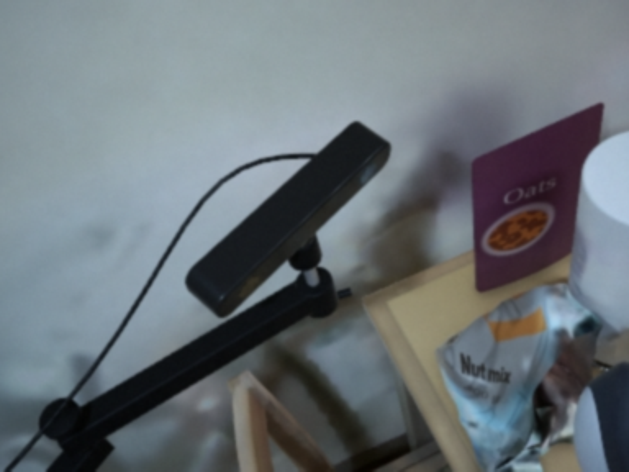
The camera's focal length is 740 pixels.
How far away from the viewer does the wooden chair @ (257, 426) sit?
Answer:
I'd say 89.6 cm.
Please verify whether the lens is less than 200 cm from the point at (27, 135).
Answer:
yes
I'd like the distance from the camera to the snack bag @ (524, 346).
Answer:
The depth is 86.0 cm.
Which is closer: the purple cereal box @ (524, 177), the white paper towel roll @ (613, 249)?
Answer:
The white paper towel roll, it seems.
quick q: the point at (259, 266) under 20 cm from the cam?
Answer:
no
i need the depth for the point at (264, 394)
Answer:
Looks like 93.8 cm.
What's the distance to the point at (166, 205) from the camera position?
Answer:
92.8 cm from the camera.
